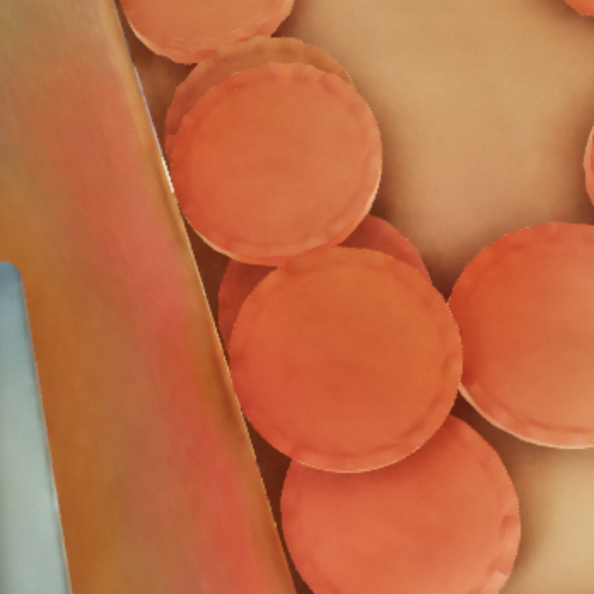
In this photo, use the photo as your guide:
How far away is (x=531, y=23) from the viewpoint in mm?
139

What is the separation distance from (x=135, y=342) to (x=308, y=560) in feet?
0.144

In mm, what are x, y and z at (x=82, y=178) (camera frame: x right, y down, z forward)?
(-26, -14, 94)

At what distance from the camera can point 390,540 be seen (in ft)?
0.380

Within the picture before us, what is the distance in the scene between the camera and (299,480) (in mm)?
118

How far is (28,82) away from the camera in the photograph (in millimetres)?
88

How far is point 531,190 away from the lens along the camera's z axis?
0.132 meters

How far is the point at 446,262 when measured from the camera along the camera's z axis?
13.0 cm

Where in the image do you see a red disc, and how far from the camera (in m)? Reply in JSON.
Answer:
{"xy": [361, 350], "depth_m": 0.117}

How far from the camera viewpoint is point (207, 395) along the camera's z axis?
0.360ft

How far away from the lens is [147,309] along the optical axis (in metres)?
0.100

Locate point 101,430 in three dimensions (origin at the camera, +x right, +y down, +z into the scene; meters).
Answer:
(-0.020, 0.014, 0.078)
